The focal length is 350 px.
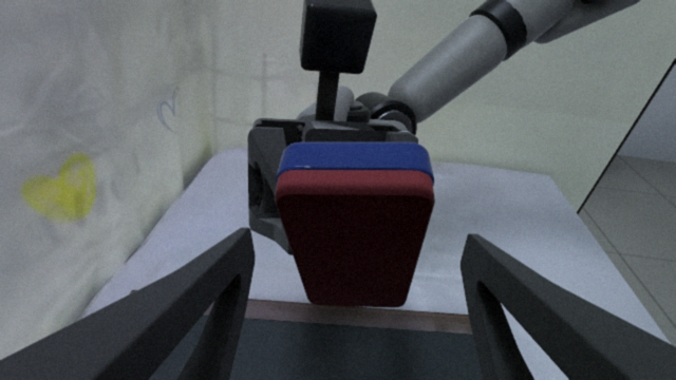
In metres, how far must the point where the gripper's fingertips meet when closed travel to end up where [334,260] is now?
0.034

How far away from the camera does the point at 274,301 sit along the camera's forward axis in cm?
38.3

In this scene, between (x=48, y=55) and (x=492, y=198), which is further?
(x=492, y=198)

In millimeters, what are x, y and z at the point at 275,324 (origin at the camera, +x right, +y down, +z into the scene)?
(-64, 138, 361)

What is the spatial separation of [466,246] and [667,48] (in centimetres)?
69.1

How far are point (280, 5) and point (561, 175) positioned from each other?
0.612 metres

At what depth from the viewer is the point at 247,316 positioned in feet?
1.197

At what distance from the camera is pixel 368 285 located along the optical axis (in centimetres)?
16.6

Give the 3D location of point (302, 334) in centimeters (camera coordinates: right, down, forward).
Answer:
(-3.6, 14.6, 35.6)

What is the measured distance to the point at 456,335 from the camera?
0.373 meters

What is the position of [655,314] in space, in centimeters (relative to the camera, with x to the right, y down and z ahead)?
(125.0, 48.9, 138.6)

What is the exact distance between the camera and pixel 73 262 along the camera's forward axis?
39.6 centimetres

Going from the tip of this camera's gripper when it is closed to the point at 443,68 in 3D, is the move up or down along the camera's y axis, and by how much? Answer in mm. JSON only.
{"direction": "up", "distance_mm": 141}

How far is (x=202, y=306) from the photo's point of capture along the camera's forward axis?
0.259 feet

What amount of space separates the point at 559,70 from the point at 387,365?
55.1 centimetres

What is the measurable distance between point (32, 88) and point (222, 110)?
308 millimetres

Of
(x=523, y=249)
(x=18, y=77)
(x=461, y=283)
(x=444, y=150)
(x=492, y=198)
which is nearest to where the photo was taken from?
(x=18, y=77)

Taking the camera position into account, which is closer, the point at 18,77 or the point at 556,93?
the point at 18,77

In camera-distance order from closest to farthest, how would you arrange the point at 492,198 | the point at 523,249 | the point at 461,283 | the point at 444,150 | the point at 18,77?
the point at 18,77 → the point at 461,283 → the point at 523,249 → the point at 492,198 → the point at 444,150

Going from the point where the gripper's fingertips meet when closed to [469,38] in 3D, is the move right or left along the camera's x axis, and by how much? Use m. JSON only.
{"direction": "right", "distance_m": 0.126}

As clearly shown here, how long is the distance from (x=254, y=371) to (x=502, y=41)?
1.311ft

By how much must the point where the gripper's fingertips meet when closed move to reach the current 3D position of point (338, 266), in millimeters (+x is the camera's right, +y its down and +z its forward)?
(-6, 15, 36)

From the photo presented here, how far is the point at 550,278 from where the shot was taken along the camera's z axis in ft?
1.533

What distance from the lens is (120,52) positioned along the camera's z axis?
0.415 meters

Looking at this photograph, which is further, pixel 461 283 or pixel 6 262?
pixel 461 283

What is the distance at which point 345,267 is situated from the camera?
151mm

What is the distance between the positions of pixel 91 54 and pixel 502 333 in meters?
0.457
